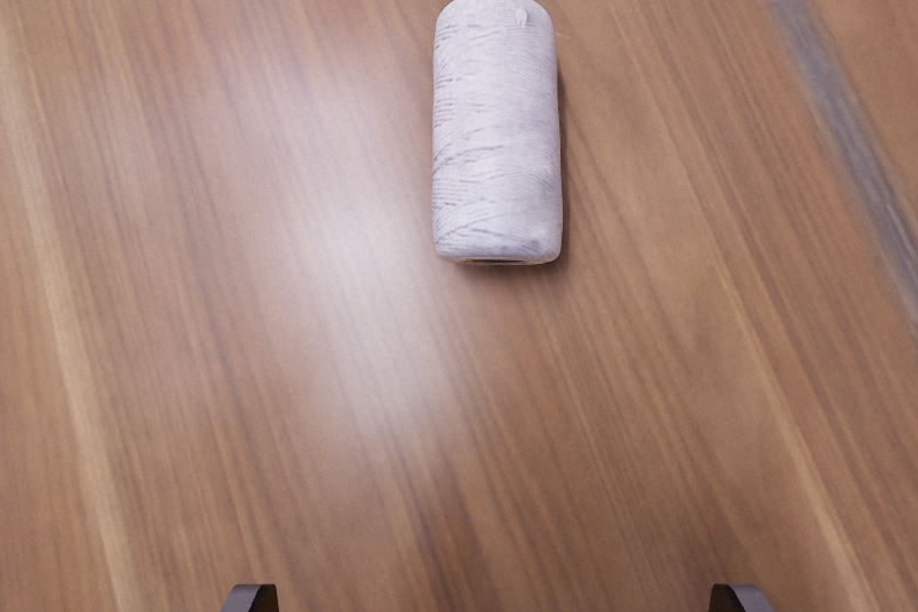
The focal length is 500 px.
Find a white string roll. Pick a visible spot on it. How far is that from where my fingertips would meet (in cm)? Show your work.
Where the fingertips would meet: pixel (492, 589), depth ~ 10.4 cm
White string roll: pixel (523, 204), depth ~ 17.0 cm
Ahead = object depth - fingertip depth = 17.0 - 10.4 = 6.6 cm
Right of the fingertips ~ 1.4 cm
Down from the fingertips ~ -8.5 cm
Distance = sqrt(ahead**2 + right**2 + down**2) = sqrt(6.6**2 + 1.4**2 + (-8.5)**2) = 10.9 cm
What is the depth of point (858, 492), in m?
0.204
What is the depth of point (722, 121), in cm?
22.5
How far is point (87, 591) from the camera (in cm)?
20.4
